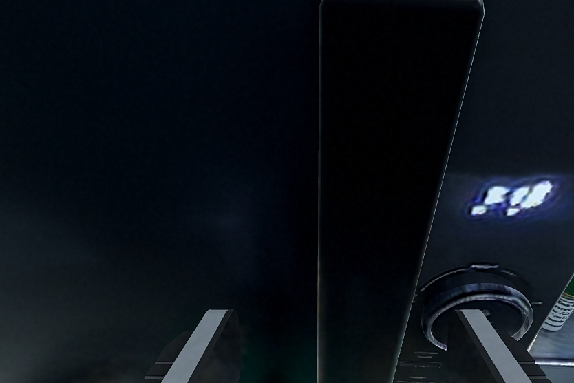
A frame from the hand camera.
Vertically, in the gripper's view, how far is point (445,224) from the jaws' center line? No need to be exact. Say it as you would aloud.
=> up two centimetres
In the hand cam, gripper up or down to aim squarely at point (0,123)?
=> up
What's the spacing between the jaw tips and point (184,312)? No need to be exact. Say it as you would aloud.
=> ten centimetres
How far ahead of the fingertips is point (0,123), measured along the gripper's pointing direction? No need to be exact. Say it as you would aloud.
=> three centimetres
